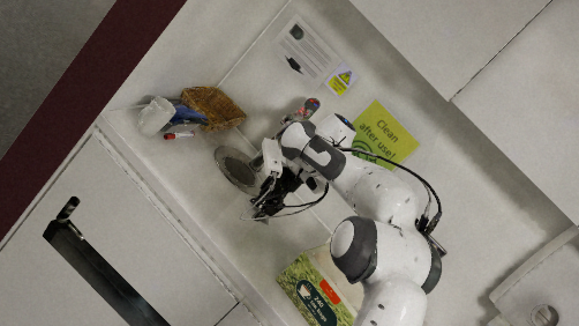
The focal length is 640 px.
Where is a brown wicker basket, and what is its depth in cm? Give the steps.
Pixel: (223, 119)
Edge pixels: (191, 89), (230, 128)
Span in the image = √((230 - 191)² + (128 - 89)²) = 55 px
Actual span ≈ 18.2 cm
Distance from the camera = focal length × actual span / span in the image = 640 × 18.2 / 55 = 211.8 cm
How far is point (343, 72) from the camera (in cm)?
208.0
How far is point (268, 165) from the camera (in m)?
1.515
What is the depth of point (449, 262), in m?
2.040
